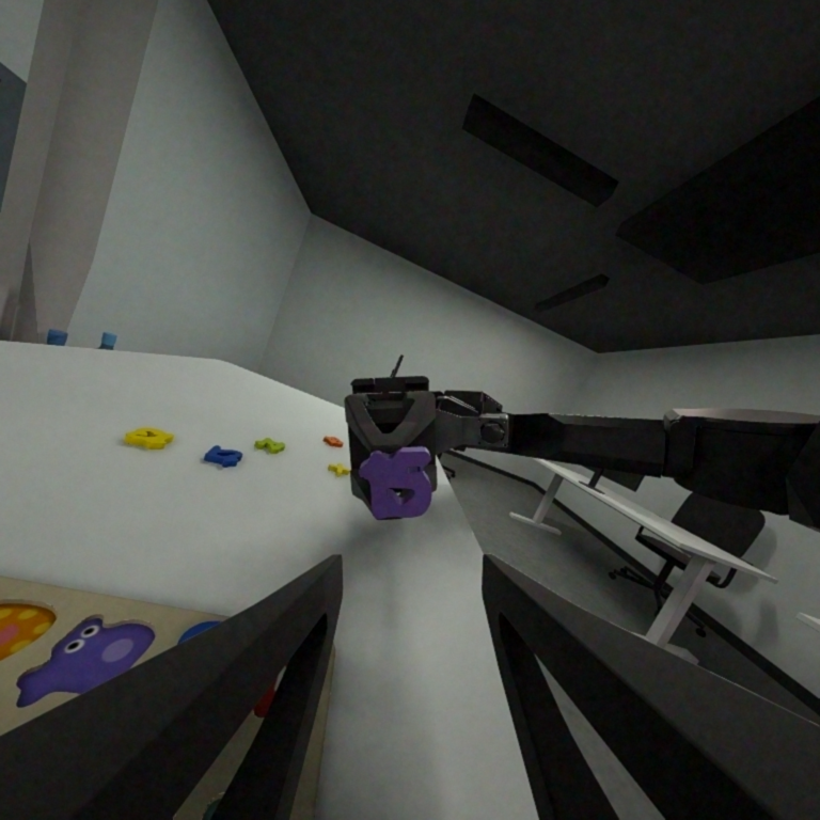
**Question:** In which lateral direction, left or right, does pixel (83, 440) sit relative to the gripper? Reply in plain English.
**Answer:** The lateral correction needed for pixel (83, 440) is to the left.

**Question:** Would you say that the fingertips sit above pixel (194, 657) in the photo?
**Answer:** Yes.

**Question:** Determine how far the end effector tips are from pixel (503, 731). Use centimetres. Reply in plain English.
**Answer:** Distance from the claw tips to pixel (503, 731) is estimated at 17.6 centimetres.

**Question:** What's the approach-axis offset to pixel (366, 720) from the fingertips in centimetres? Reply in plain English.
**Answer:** The approach depth from the fingertips to pixel (366, 720) is about 4.4 centimetres.

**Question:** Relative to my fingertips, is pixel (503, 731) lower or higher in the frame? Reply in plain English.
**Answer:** Pixel (503, 731) is lower in the frame.

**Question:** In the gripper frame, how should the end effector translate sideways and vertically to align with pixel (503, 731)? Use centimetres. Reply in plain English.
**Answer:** The in-plane displacement from the gripper axis to pixel (503, 731) amounts to 5.7 centimetres to the right and 15.6 centimetres down.

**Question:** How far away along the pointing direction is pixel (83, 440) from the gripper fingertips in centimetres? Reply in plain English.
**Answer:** Measured along the approach axis, the fingertips are short of pixel (83, 440) by 16.9 centimetres.

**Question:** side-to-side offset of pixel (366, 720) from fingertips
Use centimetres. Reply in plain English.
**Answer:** The side-to-side move that centers the gripper on pixel (366, 720) is 2.4 centimetres to the left.

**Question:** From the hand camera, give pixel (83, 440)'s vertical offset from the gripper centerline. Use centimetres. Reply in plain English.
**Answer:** From the hand camera's perspective, pixel (83, 440) is offset from the gripper centerline by 0.3 centimetres up.

